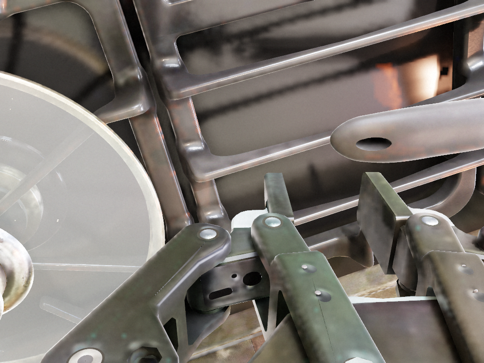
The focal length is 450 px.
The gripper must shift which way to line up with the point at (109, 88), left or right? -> Easy: left.
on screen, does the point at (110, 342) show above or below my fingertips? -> The point at (110, 342) appears below the fingertips in the photo.
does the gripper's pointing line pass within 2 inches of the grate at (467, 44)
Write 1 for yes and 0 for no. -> 0
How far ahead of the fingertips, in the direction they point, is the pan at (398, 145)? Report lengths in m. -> Around 0.033 metres to go.
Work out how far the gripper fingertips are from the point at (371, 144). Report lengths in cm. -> The gap is 4.9 centimetres.
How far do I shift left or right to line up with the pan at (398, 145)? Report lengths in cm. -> Close to 4.0 centimetres to the right.
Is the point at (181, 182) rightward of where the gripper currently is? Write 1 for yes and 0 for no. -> 0
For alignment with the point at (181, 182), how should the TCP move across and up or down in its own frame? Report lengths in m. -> Shift 0.070 metres to the left and 0.052 metres down.
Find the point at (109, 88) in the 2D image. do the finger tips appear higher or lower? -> In the 2D image, the finger tips appear lower than the point at (109, 88).
